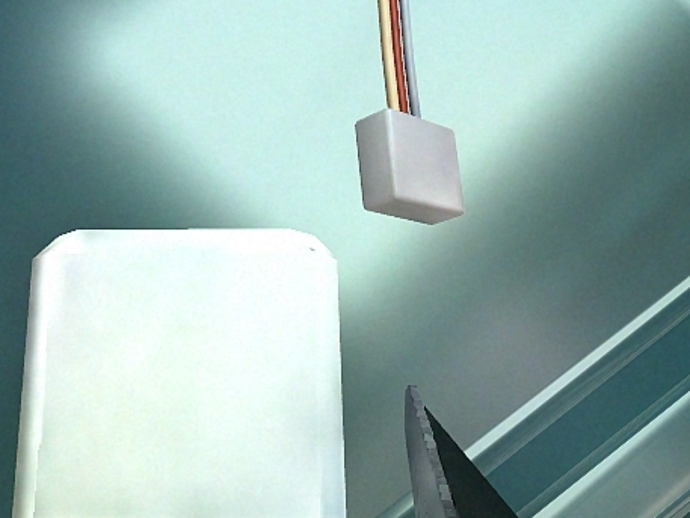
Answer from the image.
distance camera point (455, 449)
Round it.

0.09 meters or so.

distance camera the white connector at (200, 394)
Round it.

0.09 meters or so.

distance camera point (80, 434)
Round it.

0.09 meters or so.

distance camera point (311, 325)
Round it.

0.10 meters or so.

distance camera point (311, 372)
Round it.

0.10 meters or so.

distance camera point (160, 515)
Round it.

0.09 meters or so.

